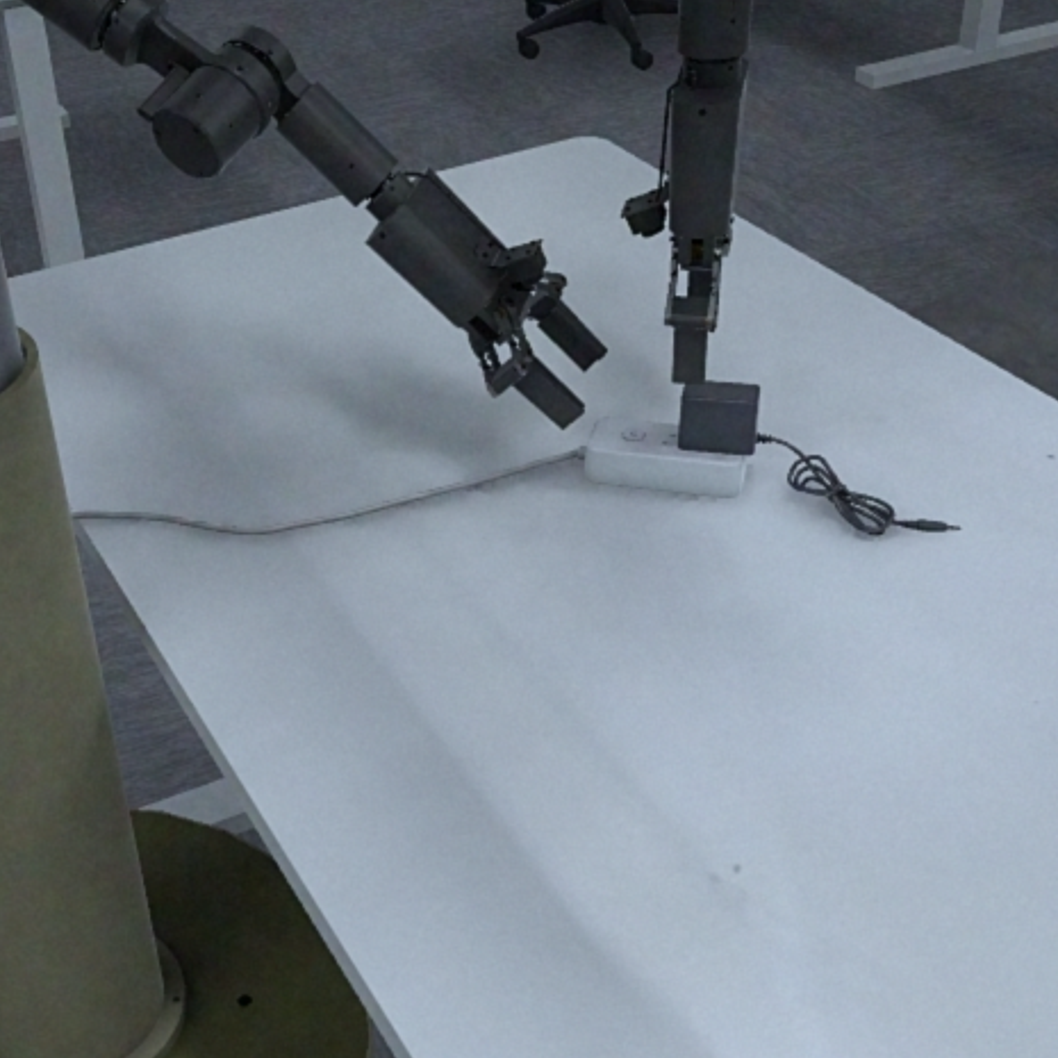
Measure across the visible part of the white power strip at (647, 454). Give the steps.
Real span ≈ 13.1 cm
Edges: (578, 447), (745, 466)
Apparent span = √((745 - 578)² + (466 - 447)²) = 168 px
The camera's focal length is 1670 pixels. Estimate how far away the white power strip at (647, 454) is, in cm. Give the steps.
Distance from the camera = focal length × real span / apparent span = 1670 × 13.1 / 168 = 130.2 cm
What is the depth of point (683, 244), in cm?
113.5
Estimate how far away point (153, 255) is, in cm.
169.2
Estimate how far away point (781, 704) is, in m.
1.07
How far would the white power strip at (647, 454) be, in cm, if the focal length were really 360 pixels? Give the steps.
Distance from the camera = focal length × real span / apparent span = 360 × 13.1 / 168 = 28.1 cm
